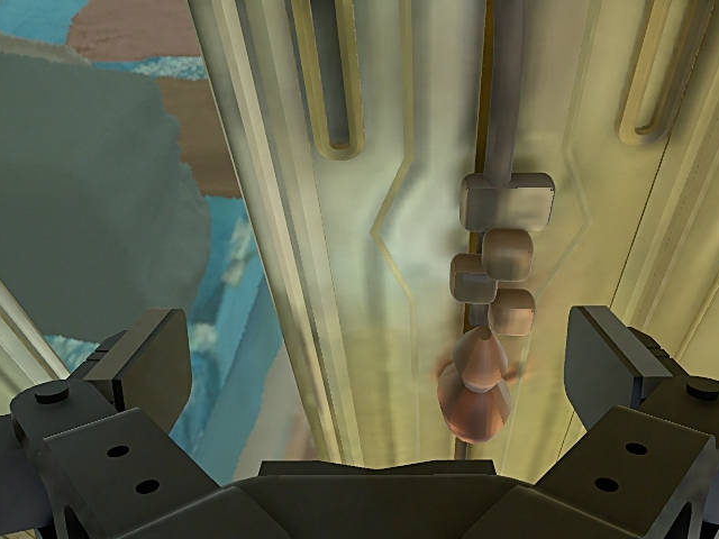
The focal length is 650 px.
Input: Quick one: depth of the point at (697, 448)?
[1] 13.8 cm
[2] 7.6 cm
[3] 25.2 cm
Output: 2
Input: In this picture, how far from the camera is the point at (483, 509)?
[1] 4.0 cm
[2] 7.6 cm
Output: 2
Input: Give me the direct distance from the point at (27, 110) to the point at (589, 295).
[1] 5.3 cm
[2] 11.5 cm
[3] 24.8 cm
Output: 3
